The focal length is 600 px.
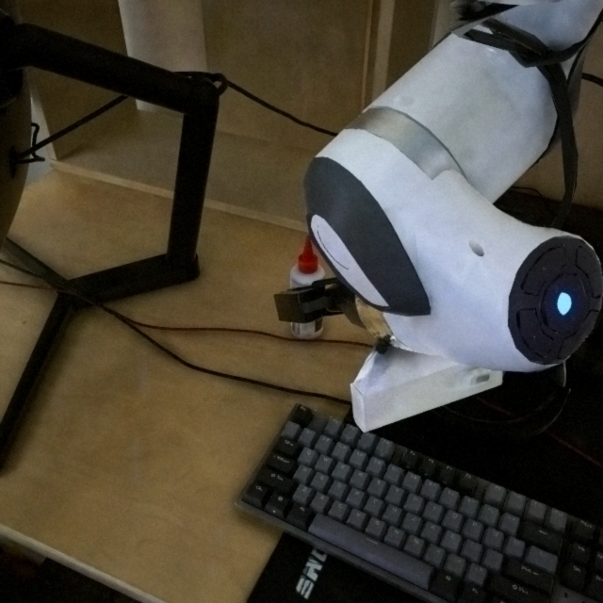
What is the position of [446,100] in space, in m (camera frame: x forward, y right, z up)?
(0.330, 0.079, 0.110)

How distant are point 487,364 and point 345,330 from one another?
0.456 meters

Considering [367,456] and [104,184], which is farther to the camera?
[104,184]

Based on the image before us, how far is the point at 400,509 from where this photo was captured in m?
0.572

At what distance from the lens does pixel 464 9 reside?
206 millimetres

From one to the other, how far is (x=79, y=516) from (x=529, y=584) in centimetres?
42.6

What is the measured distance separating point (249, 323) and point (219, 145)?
48.4 centimetres

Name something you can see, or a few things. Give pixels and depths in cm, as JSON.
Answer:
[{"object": "black monitor stand", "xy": [73, 63], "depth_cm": 63.4}, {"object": "power cable", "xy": [89, 117], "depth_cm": 71.5}]

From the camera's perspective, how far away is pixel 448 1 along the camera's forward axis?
940 mm

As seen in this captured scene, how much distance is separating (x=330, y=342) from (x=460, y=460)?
0.218 meters

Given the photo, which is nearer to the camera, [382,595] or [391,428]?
[382,595]

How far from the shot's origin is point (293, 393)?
0.715 m

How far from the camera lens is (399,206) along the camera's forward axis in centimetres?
31.7

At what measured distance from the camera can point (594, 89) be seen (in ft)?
2.904

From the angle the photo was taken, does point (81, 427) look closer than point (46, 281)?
Yes

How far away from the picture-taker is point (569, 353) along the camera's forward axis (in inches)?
12.93

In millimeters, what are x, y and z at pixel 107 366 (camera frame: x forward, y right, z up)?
(750, -240, -80)

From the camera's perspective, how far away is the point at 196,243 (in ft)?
2.773
